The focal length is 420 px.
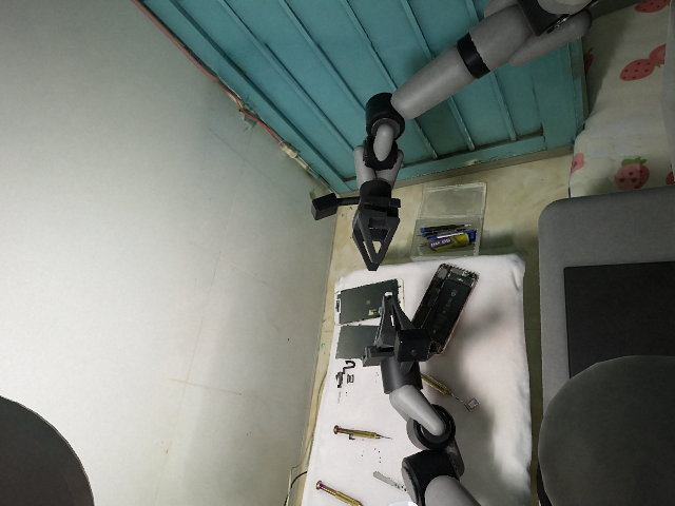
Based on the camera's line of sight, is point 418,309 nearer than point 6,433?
No

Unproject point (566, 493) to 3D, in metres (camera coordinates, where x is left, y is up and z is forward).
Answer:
(-0.080, -0.084, 0.145)

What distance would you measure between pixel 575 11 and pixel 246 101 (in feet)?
2.381

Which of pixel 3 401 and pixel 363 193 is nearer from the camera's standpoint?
pixel 3 401

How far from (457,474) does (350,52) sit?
2.562 ft

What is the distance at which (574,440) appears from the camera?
146 millimetres

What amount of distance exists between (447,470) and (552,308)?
10.90 inches

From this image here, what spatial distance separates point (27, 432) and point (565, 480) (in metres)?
0.260

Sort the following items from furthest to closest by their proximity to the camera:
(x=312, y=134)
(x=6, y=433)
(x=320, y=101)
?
(x=312, y=134), (x=320, y=101), (x=6, y=433)

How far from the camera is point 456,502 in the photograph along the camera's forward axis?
47.6cm

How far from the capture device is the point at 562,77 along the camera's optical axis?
2.709 feet

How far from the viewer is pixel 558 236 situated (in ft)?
2.144

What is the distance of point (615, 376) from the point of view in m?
0.150

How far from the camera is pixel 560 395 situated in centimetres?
16.6

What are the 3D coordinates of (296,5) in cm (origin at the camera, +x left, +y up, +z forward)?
(7.6, 46.2, 78.3)

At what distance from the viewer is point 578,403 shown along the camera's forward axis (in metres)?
0.152

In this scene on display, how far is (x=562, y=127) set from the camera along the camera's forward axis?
3.095 ft
